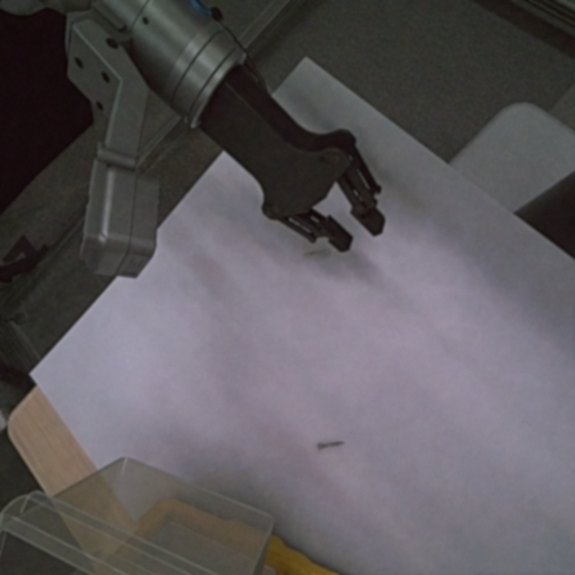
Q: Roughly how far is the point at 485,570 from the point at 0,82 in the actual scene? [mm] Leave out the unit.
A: 1686
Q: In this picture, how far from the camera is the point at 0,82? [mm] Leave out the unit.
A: 1098
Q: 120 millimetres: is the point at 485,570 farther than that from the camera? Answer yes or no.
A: Yes.
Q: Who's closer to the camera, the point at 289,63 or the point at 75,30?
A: point at 75,30
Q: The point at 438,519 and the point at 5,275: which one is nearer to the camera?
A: point at 438,519
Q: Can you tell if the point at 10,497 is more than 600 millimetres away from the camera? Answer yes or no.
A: Yes.
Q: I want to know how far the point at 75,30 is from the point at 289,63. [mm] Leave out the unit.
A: 1251
